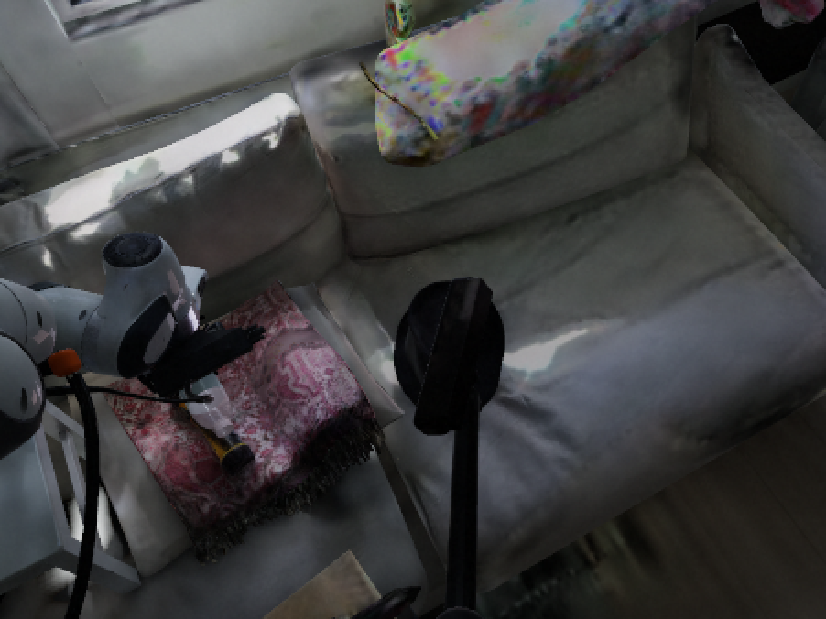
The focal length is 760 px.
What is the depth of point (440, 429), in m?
0.718
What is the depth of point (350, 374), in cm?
127.2
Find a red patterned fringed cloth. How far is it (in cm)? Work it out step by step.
Pixel: (312, 383)
Opposite edges: (157, 481), (342, 360)
Size in pixels = sqrt((342 - 157)^2 + (481 - 360)^2) = 221 px
True size ≈ 35.5 cm
Depth = focal length * true size / size in pixels = 760 * 35.5 / 221 = 122.1 cm
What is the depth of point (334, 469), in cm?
128.8
